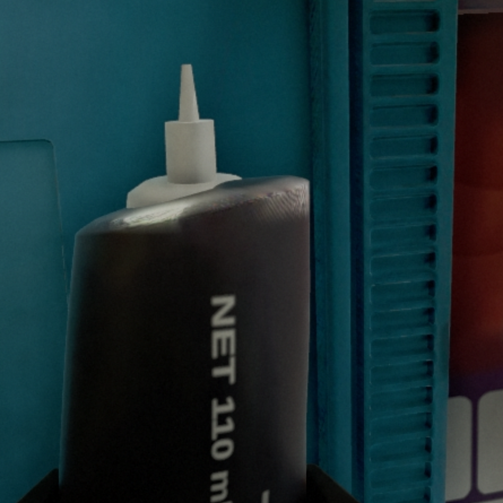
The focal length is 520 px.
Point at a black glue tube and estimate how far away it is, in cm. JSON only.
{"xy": [228, 270], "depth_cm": 6.8}
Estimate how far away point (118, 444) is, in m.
0.07
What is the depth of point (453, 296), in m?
0.13
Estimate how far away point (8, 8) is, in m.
0.10
